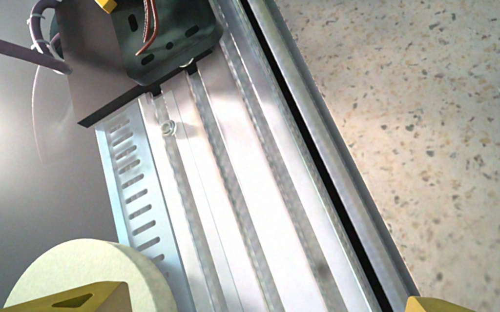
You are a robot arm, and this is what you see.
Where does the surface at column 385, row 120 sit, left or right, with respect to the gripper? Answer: right
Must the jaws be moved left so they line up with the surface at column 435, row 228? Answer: No
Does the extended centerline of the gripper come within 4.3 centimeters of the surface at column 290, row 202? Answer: No
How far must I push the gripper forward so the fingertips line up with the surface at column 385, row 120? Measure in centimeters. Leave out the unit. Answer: 14.7
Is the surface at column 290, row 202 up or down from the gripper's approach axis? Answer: down
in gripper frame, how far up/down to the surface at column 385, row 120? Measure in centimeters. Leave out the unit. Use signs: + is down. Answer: 1.4
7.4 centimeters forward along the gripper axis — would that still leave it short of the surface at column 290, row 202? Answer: Yes
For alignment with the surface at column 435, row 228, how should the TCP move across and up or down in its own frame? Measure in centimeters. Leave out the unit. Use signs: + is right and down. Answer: [7.7, 5.0]
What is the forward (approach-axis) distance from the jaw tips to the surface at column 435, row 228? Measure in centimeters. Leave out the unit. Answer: 10.2
